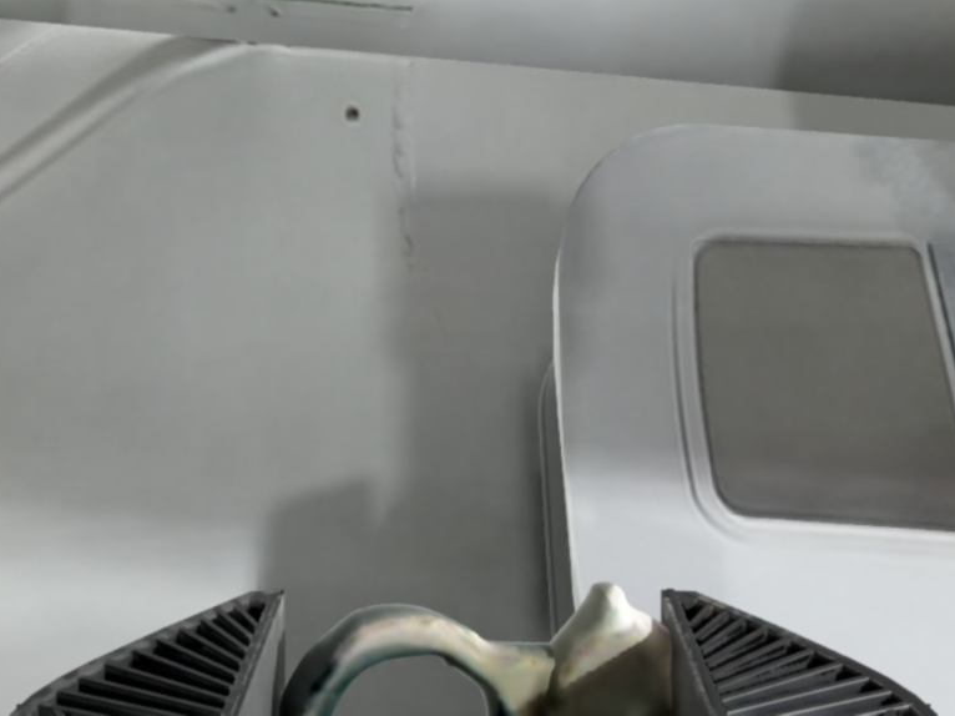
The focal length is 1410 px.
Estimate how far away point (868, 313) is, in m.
0.347
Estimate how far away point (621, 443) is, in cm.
31.7
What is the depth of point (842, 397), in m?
0.332
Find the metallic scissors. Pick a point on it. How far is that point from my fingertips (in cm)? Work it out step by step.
Where the fingertips would meet: pixel (473, 666), depth ≈ 19.4 cm
Metallic scissors: pixel (633, 667), depth ≈ 17.7 cm
Forward = object depth - fingertip depth = 17.7 - 19.4 = -1.7 cm
Right of the fingertips ≈ 2.0 cm
Down from the fingertips ≈ -0.5 cm
Distance = sqrt(forward^2 + right^2 + down^2) = sqrt((-1.7)^2 + 2.0^2 + (-0.5)^2) = 2.7 cm
